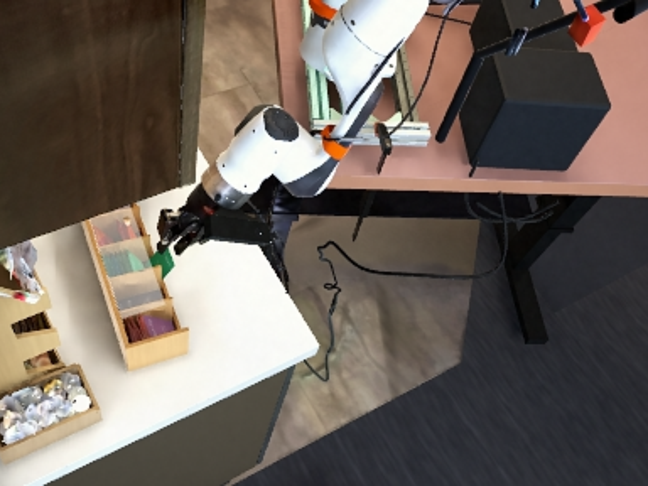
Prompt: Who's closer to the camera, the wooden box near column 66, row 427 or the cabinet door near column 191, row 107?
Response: the cabinet door

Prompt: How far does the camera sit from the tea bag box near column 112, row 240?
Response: ~1.20 meters

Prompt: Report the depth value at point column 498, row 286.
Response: ~2.61 meters

